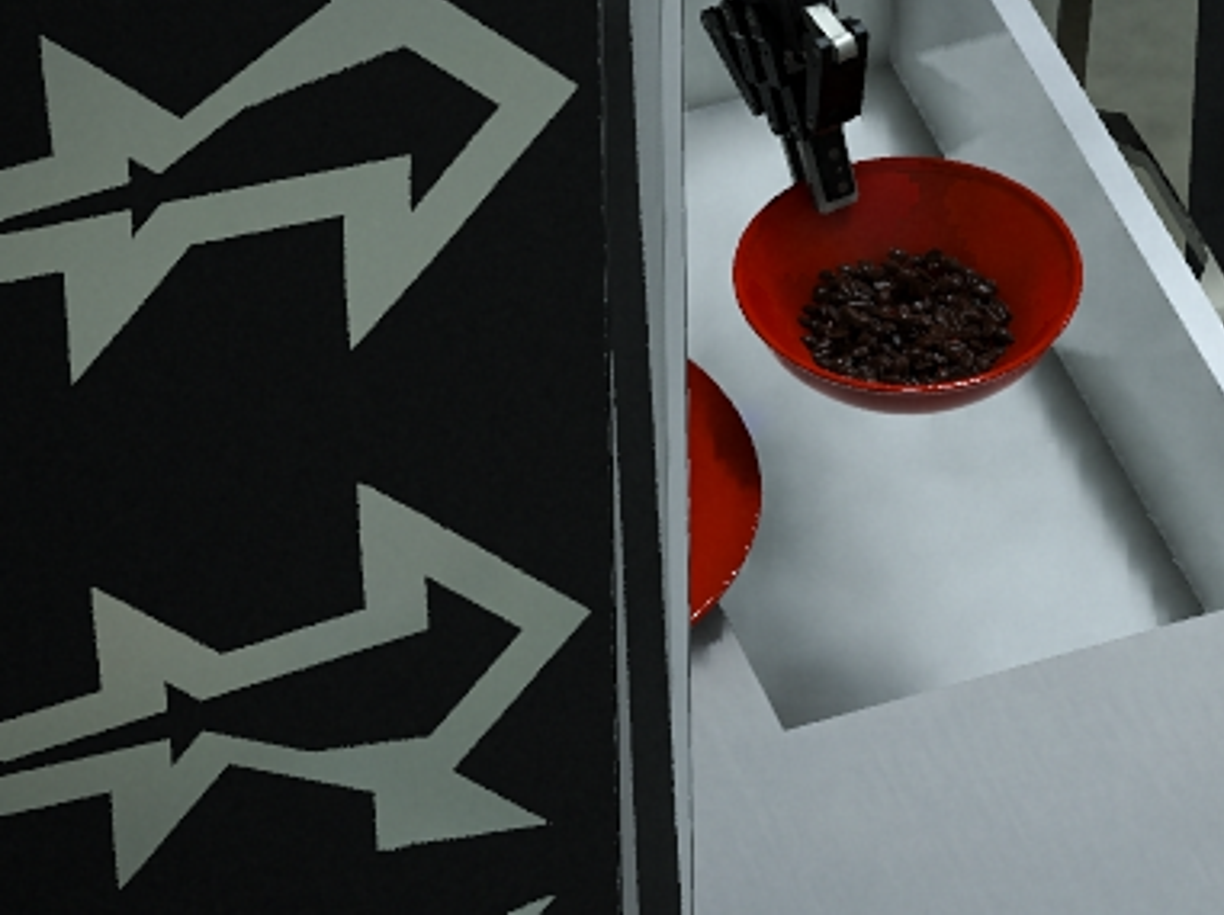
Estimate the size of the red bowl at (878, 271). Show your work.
Actual size ≈ 15.9 cm
Edge pixels: (732, 285), (1082, 285)
Size in pixels = 1082 − 732 = 350 px
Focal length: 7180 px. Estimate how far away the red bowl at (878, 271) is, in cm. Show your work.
Distance from the camera = focal length × actual size / size in pixels = 7180 × 15.9 / 350 = 326.2 cm
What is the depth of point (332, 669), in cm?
186.1
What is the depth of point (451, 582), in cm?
188.6
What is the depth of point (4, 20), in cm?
167.3
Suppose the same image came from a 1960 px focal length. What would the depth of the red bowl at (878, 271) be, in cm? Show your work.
Distance from the camera = focal length × actual size / size in pixels = 1960 × 15.9 / 350 = 89.0 cm
